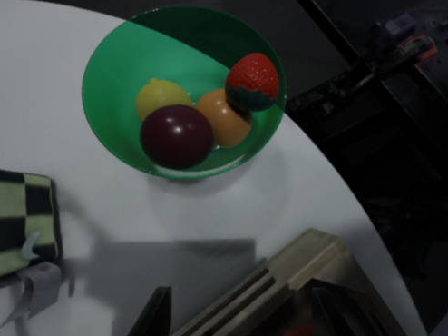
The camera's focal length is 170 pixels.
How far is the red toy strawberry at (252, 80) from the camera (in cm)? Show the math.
Real size: about 4.5 cm
Endpoints: (252, 53), (252, 111)
Apparent size = 111 - 53 = 58 px
Distance from the camera = focal length * real size / apparent size = 170 * 4.5 / 58 = 13.2 cm
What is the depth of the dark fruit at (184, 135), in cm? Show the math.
Real size: about 5.1 cm
Endpoints: (140, 143), (213, 131)
Apparent size = sqrt((213 - 140)^2 + (143 - 131)^2) = 74 px
Distance from the camera = focal length * real size / apparent size = 170 * 5.1 / 74 = 11.7 cm
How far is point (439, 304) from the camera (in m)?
0.869
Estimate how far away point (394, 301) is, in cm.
18.1
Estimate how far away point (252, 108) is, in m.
0.143
